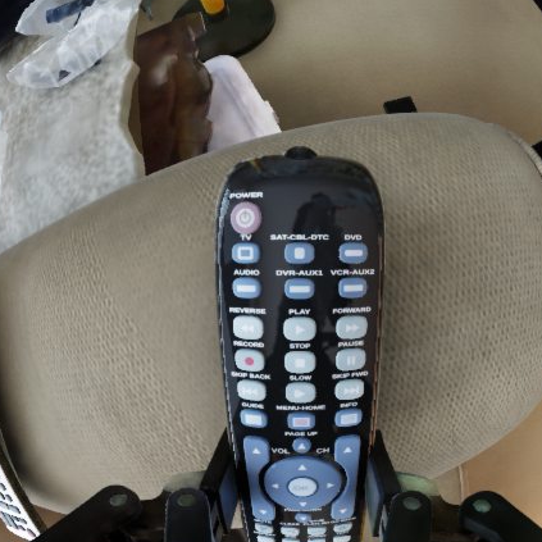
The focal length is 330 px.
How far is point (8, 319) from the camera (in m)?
0.14
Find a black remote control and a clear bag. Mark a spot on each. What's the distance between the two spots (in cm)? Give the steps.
Black remote control: at (273, 223), depth ≈ 8.4 cm
Clear bag: at (49, 57), depth ≈ 23.7 cm
Offset in the image plane ≈ 37.7 cm
Depth offset = 23.7 - 8.4 = 15.3 cm
Total distance = sqrt(offset in the image plane^2 + depth offset^2) = sqrt(37.7^2 + 15.3^2) = 40.7 cm
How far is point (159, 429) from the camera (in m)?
0.13
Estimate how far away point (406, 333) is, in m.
0.12
